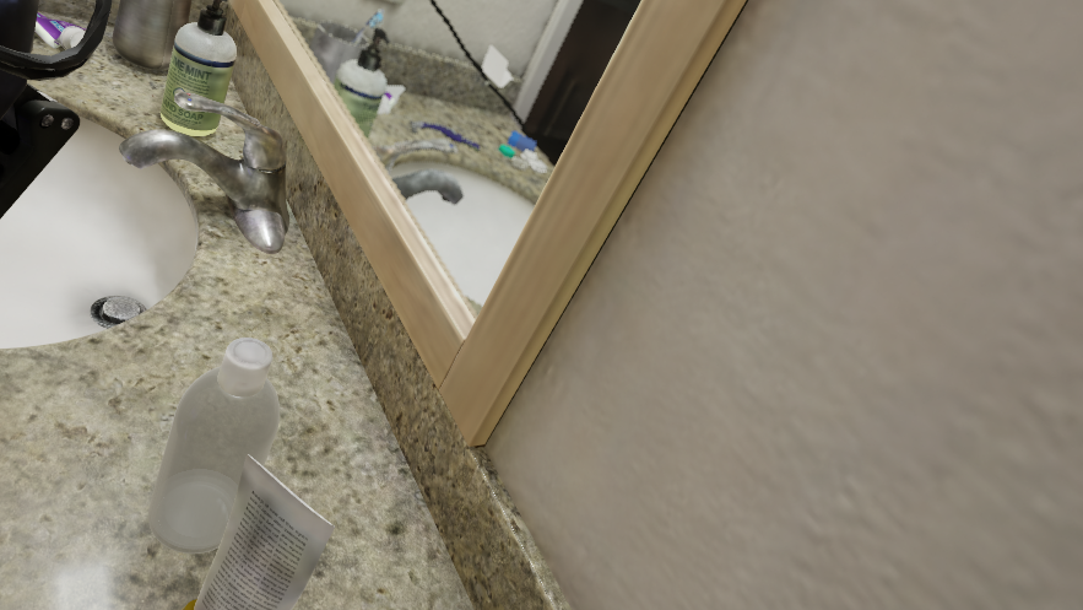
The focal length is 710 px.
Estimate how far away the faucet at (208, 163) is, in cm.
72.8
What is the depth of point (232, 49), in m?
0.841
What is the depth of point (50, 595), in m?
0.412
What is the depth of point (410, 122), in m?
0.656
